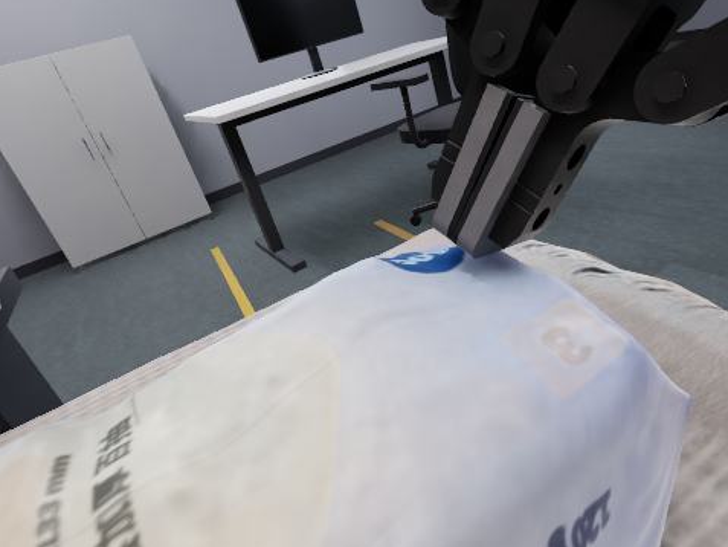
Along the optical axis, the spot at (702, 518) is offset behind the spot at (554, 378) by 6.8 centimeters.
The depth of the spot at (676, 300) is 24.5 centimeters.
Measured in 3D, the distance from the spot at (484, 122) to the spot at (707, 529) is 14.1 centimeters.
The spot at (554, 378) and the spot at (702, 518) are 11.6 centimeters apart.
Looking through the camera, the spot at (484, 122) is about 10.9 centimeters away.
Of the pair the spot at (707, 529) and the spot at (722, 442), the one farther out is the spot at (722, 442).
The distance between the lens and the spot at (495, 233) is 11.7 centimeters.
